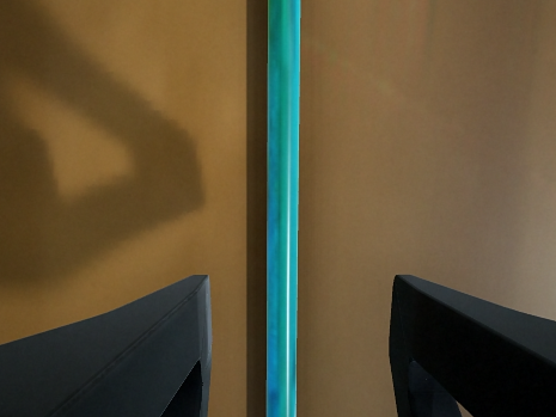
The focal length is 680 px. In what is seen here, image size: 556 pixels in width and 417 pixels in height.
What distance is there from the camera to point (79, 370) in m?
0.048

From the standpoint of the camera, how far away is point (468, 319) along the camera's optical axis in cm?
6.8

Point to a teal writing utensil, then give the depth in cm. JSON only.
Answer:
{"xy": [281, 208], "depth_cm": 14.0}

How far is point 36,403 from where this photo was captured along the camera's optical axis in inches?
1.62

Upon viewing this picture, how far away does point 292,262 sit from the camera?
14.2cm

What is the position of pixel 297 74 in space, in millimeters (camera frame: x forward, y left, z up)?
(137, -4, 27)

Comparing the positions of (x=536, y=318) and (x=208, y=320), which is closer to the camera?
(x=536, y=318)

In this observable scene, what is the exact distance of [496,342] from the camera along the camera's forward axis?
0.061 m

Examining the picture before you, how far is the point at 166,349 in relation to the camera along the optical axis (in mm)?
69

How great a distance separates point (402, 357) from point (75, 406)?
0.210ft

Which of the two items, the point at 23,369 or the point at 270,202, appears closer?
the point at 23,369

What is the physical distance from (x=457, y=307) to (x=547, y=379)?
0.023 metres

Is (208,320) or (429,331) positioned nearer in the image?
(429,331)

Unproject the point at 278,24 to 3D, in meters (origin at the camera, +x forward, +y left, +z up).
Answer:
(0.135, 0.000, 0.037)

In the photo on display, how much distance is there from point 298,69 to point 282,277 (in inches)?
1.69

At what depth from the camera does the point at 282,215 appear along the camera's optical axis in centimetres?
14.0

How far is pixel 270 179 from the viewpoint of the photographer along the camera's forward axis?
141 mm
